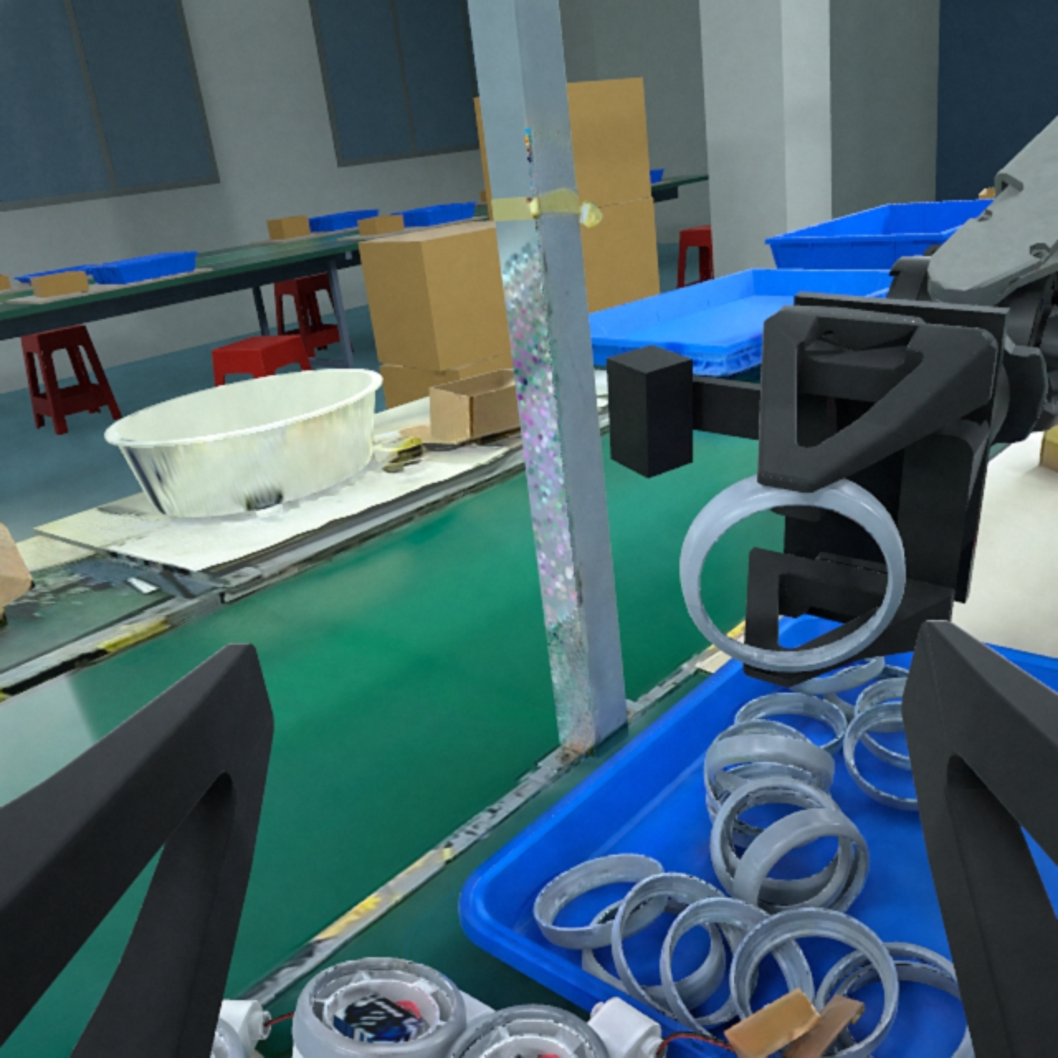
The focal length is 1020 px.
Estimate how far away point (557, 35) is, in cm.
45.8
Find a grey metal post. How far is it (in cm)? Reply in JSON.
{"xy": [584, 652], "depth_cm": 54.8}
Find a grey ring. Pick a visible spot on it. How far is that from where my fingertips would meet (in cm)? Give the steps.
Where the fingertips would meet: pixel (581, 670), depth ~ 11.9 cm
Grey ring: pixel (723, 509), depth ~ 26.6 cm
Forward = object depth - fingertip depth = 26.6 - 11.9 = 14.7 cm
Right of the fingertips ~ 4.5 cm
Down from the fingertips ~ -2.2 cm
Distance = sqrt(forward**2 + right**2 + down**2) = sqrt(14.7**2 + 4.5**2 + (-2.2)**2) = 15.5 cm
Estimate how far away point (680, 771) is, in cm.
54.3
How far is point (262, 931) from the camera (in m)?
0.48
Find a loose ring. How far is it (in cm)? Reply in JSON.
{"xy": [695, 913], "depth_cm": 40.6}
